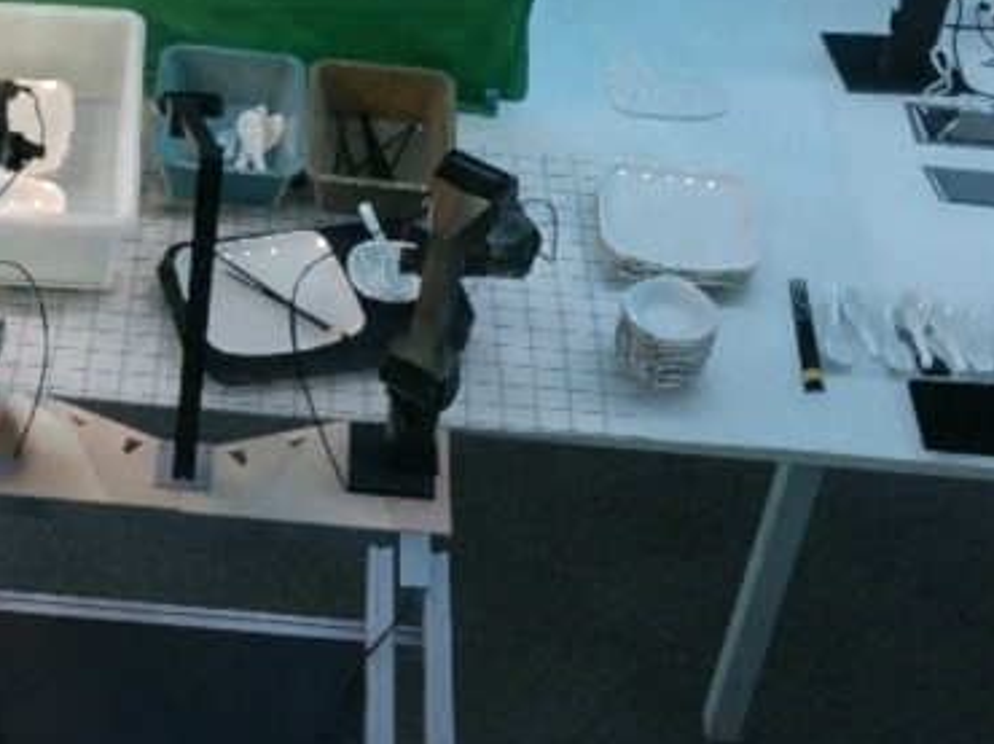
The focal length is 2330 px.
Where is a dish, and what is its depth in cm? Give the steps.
Pixel: (662, 312)
Endpoints: (625, 308), (719, 308)
Span in pixels = 719 - 625 = 94 px
True span ≈ 13.2 cm
Distance from the camera = focal length × true span / span in pixels = 2330 × 13.2 / 94 = 327.2 cm
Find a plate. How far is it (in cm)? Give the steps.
Pixel: (629, 192)
Endpoints: (599, 208), (757, 227)
Span in pixels = √((757 - 599)² + (227 - 208)²) = 159 px
True span ≈ 23.9 cm
Distance from the camera = focal length × true span / span in pixels = 2330 × 23.9 / 159 = 350.2 cm
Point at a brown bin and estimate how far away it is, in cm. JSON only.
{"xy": [337, 84], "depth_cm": 368.6}
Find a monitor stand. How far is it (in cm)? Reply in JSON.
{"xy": [861, 68], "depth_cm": 393.8}
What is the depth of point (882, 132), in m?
3.816
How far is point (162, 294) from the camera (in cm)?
334.3
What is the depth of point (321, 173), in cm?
358.6
